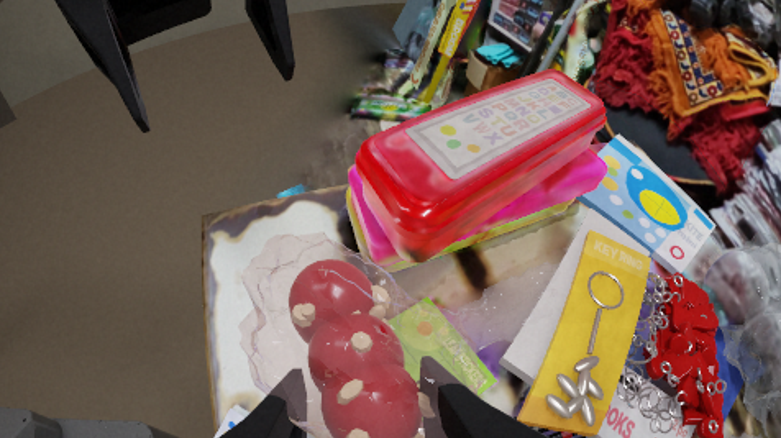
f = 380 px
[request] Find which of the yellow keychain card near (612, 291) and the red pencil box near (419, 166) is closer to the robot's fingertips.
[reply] the red pencil box
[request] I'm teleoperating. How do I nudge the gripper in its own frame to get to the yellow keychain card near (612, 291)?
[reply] right: 18.3 cm, down: 4.1 cm, forward: 11.2 cm
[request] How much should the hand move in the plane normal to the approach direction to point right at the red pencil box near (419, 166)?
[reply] right: 3.2 cm, up: 4.1 cm
